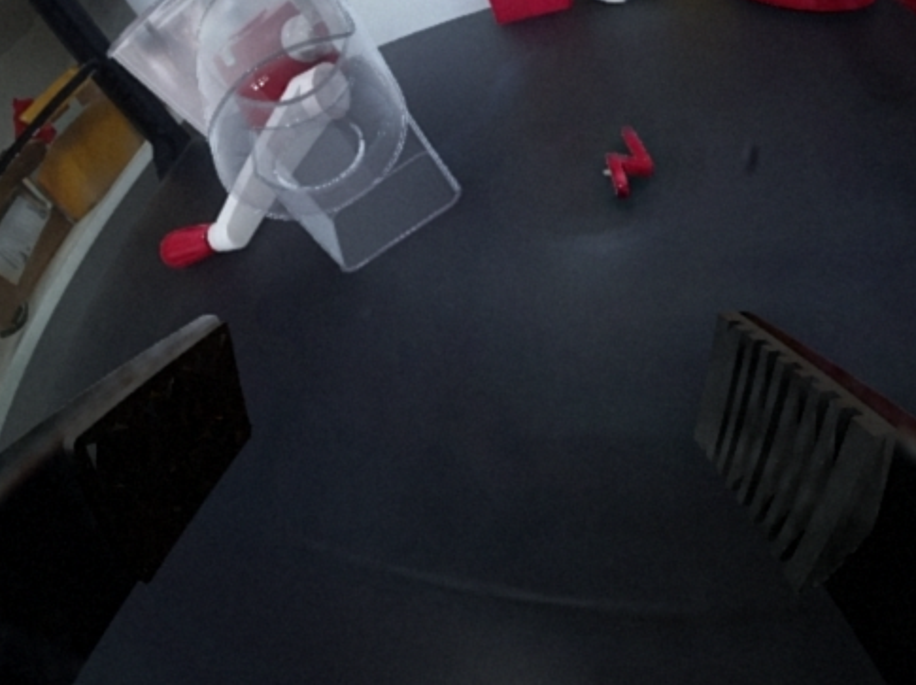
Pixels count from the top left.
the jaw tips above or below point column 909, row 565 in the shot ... above
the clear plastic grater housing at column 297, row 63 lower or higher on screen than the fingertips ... higher
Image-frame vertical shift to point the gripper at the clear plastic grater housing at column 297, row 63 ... up
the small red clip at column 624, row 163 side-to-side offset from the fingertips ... right by 57 millimeters
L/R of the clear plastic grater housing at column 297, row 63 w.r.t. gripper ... left
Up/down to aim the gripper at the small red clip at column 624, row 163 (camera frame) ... up
